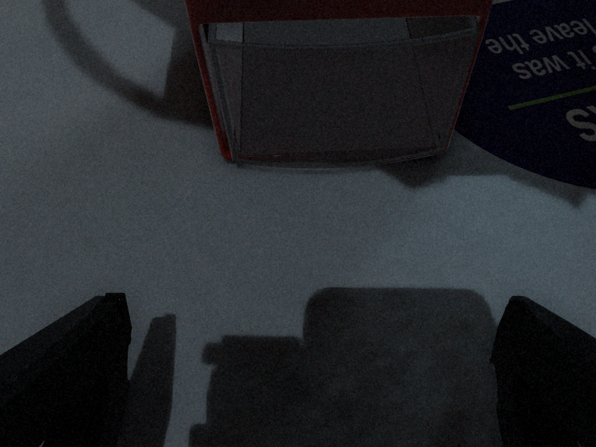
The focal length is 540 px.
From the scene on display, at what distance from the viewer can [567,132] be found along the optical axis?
15.3cm

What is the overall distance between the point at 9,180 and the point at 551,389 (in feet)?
0.465

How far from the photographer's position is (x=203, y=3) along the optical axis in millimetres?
107

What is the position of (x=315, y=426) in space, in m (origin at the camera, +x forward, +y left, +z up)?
(0.113, -0.004, -0.042)

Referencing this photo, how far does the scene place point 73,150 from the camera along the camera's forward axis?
15.5cm

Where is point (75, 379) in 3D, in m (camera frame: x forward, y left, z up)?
(0.077, 0.032, -0.022)

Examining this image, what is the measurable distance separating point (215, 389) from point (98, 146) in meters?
0.080

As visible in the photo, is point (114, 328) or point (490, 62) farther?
point (490, 62)

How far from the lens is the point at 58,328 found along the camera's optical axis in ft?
0.267

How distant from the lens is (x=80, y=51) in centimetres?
17.7

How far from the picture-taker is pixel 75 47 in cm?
17.8

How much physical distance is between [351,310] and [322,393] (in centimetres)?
2.0

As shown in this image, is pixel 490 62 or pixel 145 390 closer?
pixel 145 390

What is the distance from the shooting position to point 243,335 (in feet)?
0.406

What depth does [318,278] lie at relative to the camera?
0.429ft

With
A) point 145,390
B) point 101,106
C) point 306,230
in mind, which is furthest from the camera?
point 101,106

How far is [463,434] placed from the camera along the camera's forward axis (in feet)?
0.363

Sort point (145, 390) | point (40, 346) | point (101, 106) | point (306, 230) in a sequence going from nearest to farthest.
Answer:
point (40, 346) < point (145, 390) < point (306, 230) < point (101, 106)

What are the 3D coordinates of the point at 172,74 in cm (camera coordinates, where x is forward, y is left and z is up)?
(17.0, 4.0, 4.7)

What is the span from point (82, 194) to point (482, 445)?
116 millimetres

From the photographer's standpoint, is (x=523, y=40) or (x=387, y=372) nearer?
(x=387, y=372)
